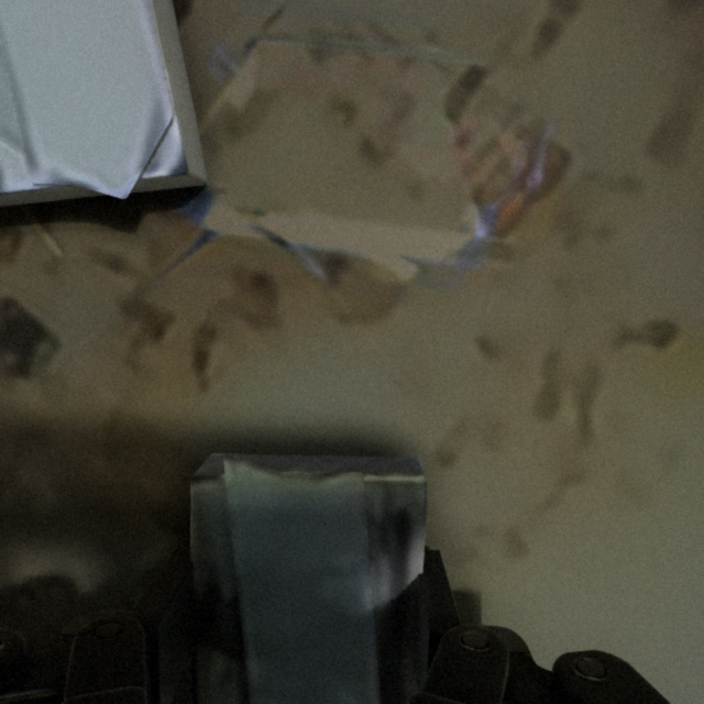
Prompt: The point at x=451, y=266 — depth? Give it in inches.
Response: 5.9 inches

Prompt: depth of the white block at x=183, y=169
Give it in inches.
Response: 5.1 inches

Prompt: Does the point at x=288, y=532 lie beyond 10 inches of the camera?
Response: no

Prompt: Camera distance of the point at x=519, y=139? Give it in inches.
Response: 5.7 inches

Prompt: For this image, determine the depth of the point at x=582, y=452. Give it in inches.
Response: 6.1 inches

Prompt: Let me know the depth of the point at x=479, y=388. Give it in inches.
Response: 6.1 inches

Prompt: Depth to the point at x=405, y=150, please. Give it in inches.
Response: 5.8 inches

